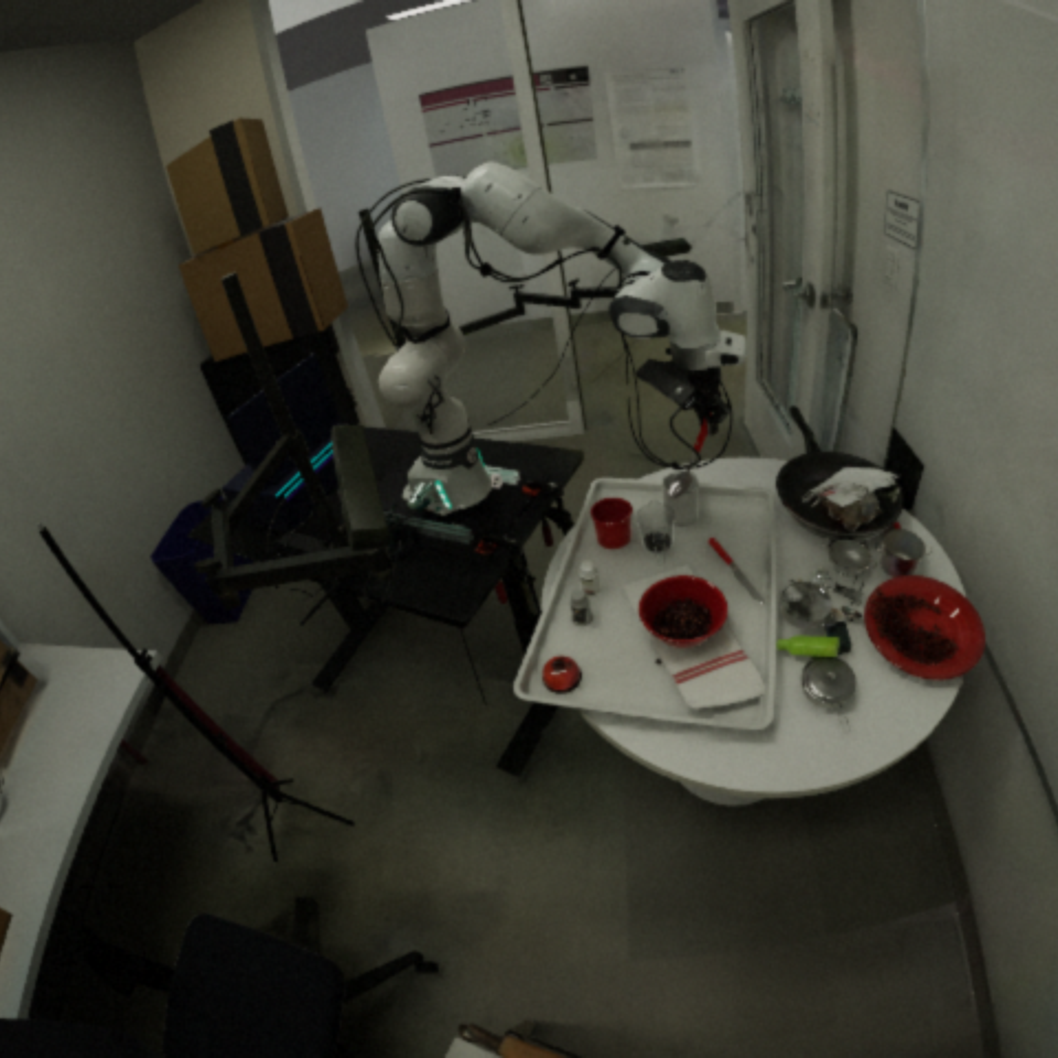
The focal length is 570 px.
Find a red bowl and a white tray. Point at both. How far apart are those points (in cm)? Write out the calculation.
Red bowl: at (697, 591), depth ≈ 106.3 cm
White tray: at (616, 675), depth ≈ 98.9 cm
Difference in the image plane ≈ 21.5 cm
Depth difference = 106.3 - 98.9 = 7.4 cm
Straight-line distance = √(difference in the image plane² + depth difference²) = √(21.5² + 7.4²) = 22.7 cm
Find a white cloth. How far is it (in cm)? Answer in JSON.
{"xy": [858, 490], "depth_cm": 113.5}
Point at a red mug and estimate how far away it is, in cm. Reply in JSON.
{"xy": [620, 512], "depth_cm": 126.6}
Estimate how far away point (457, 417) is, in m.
1.143
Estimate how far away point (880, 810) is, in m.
1.323
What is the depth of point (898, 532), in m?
1.075
